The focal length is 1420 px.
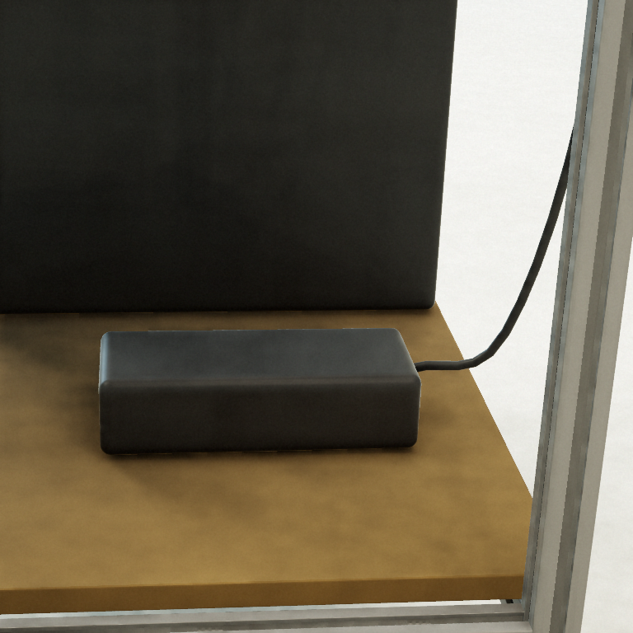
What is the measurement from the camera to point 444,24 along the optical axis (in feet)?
2.362

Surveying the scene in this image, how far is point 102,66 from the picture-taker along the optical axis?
0.707m

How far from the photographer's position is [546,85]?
2.015 meters

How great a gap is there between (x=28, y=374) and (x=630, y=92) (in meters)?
0.352

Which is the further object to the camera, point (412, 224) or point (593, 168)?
point (412, 224)

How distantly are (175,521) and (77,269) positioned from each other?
0.218m

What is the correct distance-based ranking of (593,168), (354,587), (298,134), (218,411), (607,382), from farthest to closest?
(298,134) → (218,411) → (354,587) → (607,382) → (593,168)

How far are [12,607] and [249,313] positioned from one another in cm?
28.1

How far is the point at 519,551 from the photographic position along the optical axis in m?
0.558

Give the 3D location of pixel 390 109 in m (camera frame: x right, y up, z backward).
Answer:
(0.038, 0.107, -0.734)

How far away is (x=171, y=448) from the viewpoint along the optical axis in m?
0.615

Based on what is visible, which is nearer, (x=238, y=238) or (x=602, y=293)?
(x=602, y=293)

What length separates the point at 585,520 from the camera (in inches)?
20.17

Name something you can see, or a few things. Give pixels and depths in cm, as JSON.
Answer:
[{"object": "power supply brick", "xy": [141, 373], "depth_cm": 61.0}]

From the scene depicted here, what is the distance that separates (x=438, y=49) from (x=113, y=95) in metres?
0.167

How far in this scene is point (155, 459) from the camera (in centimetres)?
61.6

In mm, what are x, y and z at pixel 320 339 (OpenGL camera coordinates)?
(2, -10, -652)

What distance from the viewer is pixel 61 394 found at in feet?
2.203
